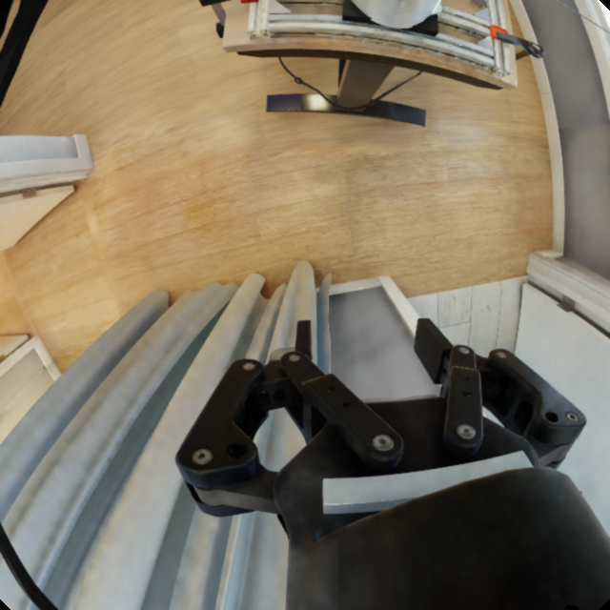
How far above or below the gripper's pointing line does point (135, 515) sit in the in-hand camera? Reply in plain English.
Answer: Roughly 32.0 cm down.
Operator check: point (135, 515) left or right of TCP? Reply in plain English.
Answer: I'd say left.
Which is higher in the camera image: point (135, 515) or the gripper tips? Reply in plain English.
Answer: In the camera image, the gripper tips appear higher than point (135, 515).
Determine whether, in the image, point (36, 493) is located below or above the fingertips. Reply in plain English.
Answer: In the image, point (36, 493) is below the fingertips.
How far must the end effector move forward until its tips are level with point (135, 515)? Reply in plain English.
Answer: Approximately 1.3 cm.
